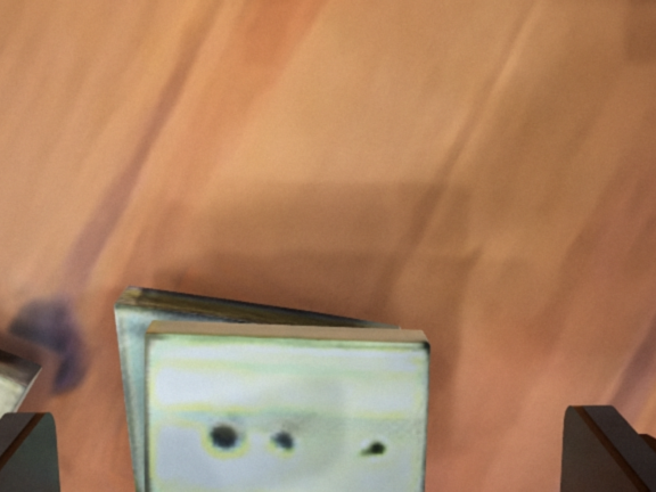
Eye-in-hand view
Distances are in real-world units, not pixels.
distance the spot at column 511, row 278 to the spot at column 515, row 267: 0.3cm
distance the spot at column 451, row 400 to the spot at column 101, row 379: 9.4cm
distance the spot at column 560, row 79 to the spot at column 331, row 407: 9.9cm
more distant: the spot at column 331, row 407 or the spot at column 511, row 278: The spot at column 511, row 278
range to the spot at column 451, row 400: 23.1cm
